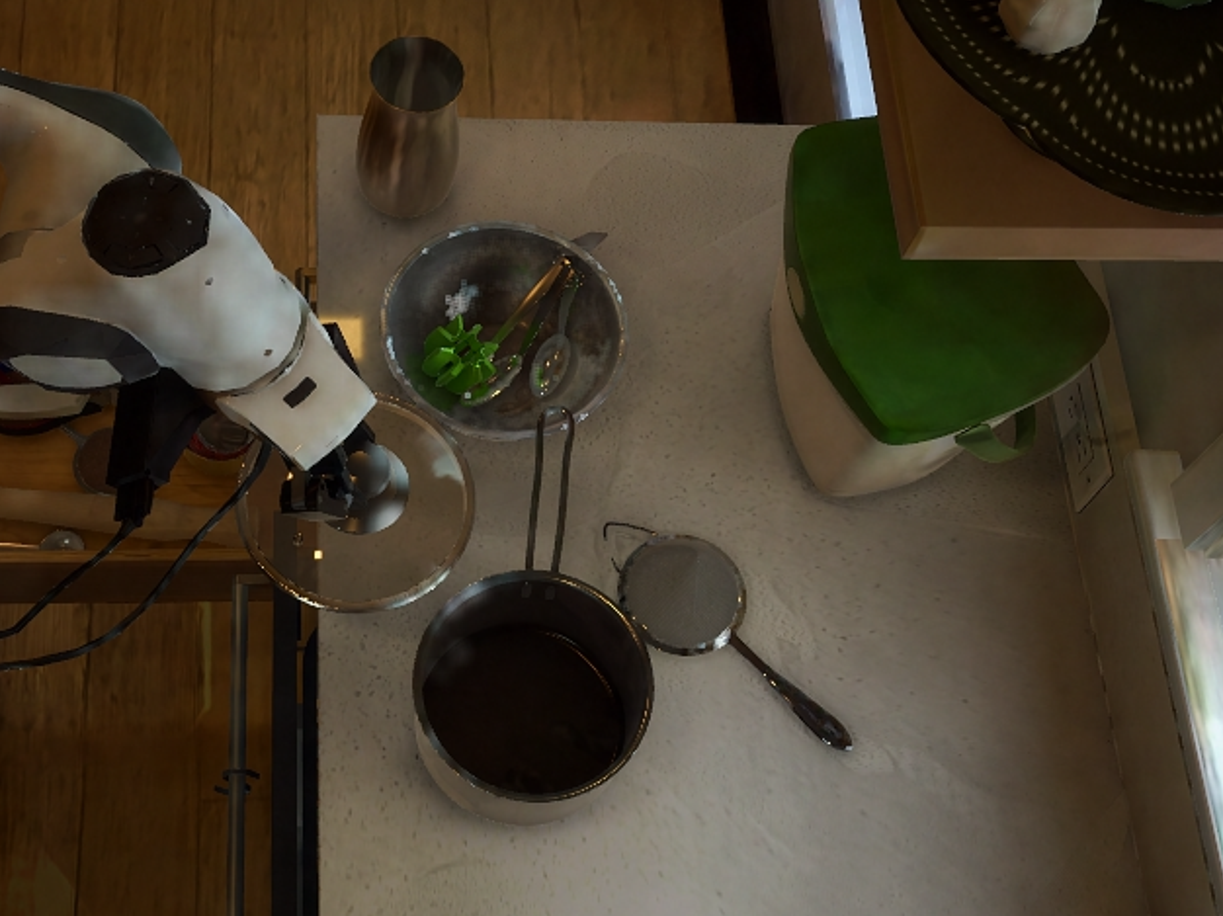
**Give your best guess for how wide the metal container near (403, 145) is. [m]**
0.08

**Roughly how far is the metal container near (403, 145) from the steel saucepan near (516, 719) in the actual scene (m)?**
0.47

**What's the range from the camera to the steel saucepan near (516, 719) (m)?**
1.46

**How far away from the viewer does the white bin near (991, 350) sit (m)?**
1.40

